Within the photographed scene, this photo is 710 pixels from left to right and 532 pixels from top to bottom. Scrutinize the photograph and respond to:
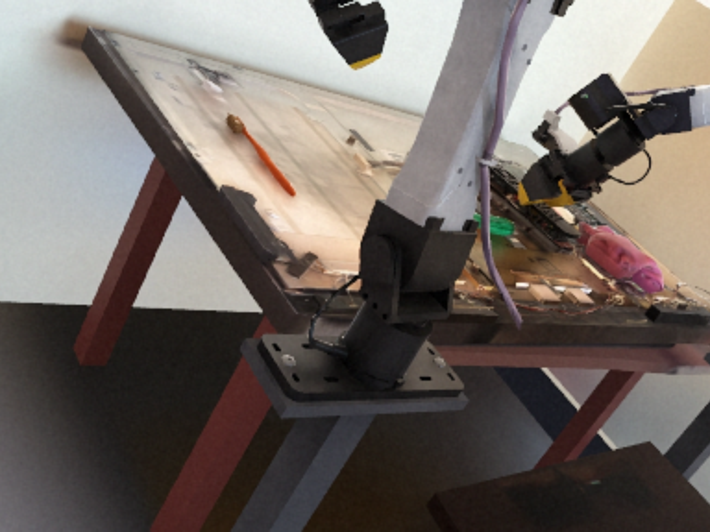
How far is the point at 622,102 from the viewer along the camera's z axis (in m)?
1.211

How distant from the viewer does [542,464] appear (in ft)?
6.061

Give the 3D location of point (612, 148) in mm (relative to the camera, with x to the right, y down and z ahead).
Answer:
(376, -171, 1231)

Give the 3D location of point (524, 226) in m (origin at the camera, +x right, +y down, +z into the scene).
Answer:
(0.269, -0.063, 1.348)

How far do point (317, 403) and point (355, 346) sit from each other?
0.207 ft

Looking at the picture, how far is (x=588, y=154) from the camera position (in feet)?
4.119

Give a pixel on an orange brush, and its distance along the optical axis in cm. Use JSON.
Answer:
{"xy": [280, 176], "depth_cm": 103.7}

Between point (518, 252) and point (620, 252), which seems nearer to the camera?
point (518, 252)

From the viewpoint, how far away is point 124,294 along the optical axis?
1.421m

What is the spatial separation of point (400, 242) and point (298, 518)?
30.3cm

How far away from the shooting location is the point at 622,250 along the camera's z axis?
1.315m

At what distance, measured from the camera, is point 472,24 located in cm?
63.9

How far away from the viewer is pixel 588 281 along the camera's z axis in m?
1.259

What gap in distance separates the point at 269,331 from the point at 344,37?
0.403 metres

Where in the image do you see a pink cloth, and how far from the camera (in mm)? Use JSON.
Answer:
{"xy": [624, 259], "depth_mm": 1303}

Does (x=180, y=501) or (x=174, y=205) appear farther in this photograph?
(x=174, y=205)

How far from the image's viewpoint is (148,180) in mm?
1341

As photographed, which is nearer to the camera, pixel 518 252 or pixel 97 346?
pixel 518 252

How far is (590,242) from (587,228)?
0.145 feet
